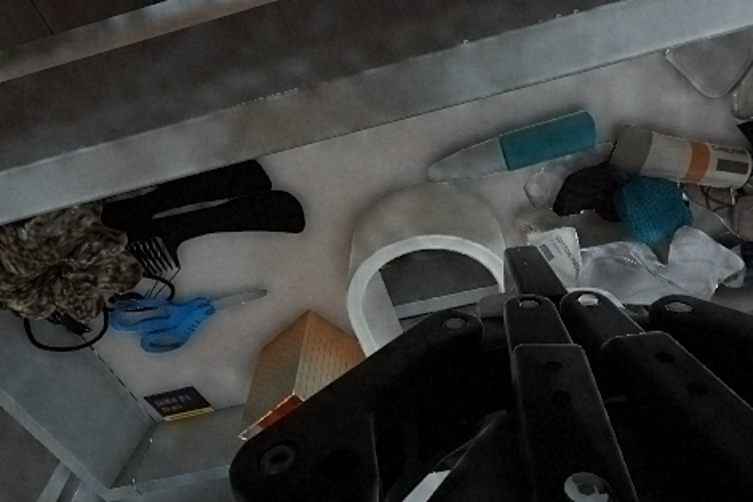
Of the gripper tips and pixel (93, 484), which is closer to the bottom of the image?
Pixel (93, 484) is nearer the bottom of the image than the gripper tips.
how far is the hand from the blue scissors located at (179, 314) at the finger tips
Distance is 0.372 metres.
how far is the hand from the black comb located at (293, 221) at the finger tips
Distance is 0.271 metres.
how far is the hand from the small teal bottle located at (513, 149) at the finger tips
Distance is 0.203 metres.
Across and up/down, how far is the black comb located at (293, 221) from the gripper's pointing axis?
Move the gripper 0.121 metres left and 0.060 metres down.
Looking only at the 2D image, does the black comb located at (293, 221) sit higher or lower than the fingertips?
In the 2D image, the black comb located at (293, 221) appears higher than the fingertips.
